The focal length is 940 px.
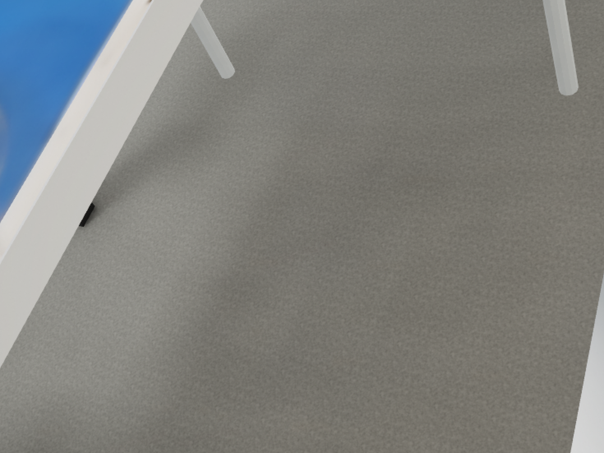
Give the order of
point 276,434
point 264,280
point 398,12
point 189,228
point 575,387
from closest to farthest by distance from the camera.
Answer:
1. point 575,387
2. point 276,434
3. point 264,280
4. point 189,228
5. point 398,12

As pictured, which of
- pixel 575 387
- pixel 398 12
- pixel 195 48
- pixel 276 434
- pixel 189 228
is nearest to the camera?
pixel 575 387

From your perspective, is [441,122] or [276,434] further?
[441,122]

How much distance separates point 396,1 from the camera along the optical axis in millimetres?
1432

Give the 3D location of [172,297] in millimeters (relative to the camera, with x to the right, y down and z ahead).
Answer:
(-172, 94, 1245)

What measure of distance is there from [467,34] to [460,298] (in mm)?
431

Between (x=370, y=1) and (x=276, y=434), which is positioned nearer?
(x=276, y=434)

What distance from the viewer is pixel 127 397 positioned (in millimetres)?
1176

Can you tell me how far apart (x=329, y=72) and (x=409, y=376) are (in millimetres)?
518

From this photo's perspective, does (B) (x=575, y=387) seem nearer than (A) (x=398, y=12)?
Yes

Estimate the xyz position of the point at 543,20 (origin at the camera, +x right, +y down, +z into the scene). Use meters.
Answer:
(0.331, -0.281, 1.309)

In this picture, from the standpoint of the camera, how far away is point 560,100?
122.0cm

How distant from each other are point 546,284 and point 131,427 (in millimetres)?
521

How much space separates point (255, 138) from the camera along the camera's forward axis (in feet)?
4.474

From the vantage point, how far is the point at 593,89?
3.978 feet

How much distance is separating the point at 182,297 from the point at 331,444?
0.308m

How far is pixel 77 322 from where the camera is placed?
1.274 m

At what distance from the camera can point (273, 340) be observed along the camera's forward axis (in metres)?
1.153

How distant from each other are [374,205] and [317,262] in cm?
10.5

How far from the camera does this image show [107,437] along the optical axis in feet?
3.776

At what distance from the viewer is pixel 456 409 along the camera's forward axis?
1.024 m

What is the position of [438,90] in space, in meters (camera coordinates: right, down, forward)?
(0.186, -0.187, 1.300)

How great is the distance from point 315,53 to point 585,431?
4.323 ft
